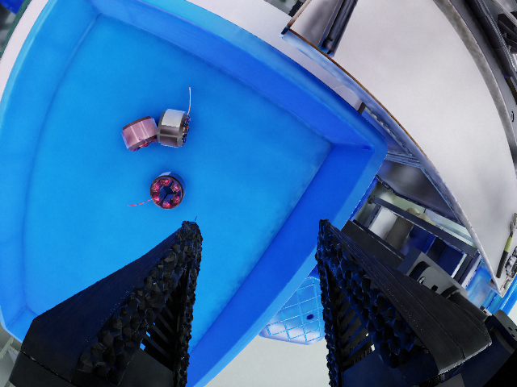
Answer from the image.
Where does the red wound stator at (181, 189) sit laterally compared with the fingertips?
left: 3.0 inches
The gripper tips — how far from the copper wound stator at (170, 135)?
5.4 inches
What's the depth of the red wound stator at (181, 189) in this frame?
8.5 inches
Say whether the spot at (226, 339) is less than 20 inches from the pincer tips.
yes
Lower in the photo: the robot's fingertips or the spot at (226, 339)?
the spot at (226, 339)
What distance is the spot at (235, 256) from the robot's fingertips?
7.3 inches
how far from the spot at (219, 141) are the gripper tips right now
6.1 inches
